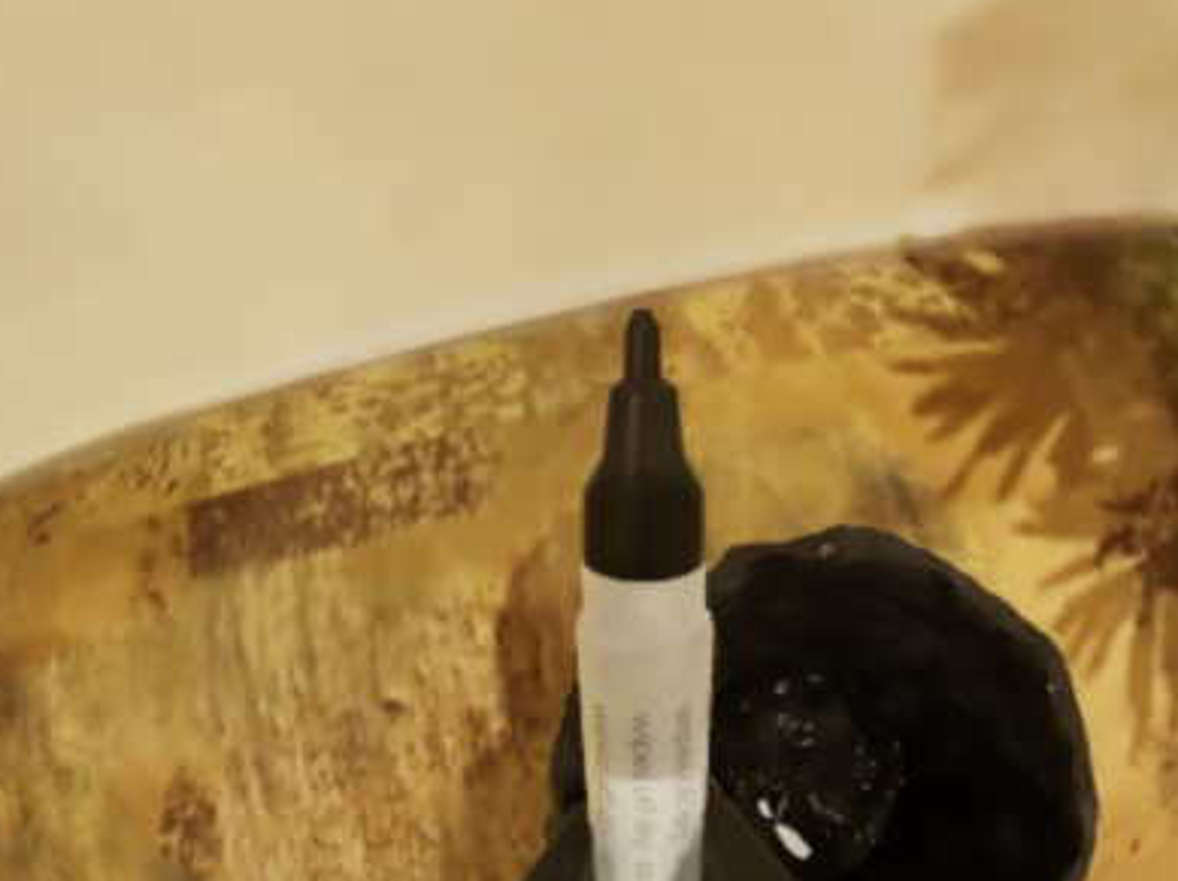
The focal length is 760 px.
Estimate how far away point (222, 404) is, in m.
0.688
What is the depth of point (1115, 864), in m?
0.535
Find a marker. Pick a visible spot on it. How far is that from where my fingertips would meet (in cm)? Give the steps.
Where the fingertips would meet: at (646, 828), depth ≈ 10.9 cm
Marker: at (637, 676), depth ≈ 8.1 cm
Ahead = object depth - fingertip depth = 8.1 - 10.9 = -2.8 cm
Right of the fingertips ≈ -0.1 cm
Down from the fingertips ≈ -2.9 cm
Straight-line distance = sqrt(ahead^2 + right^2 + down^2) = sqrt((-2.8)^2 + (-0.1)^2 + (-2.9)^2) = 4.0 cm
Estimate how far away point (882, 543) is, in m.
0.360
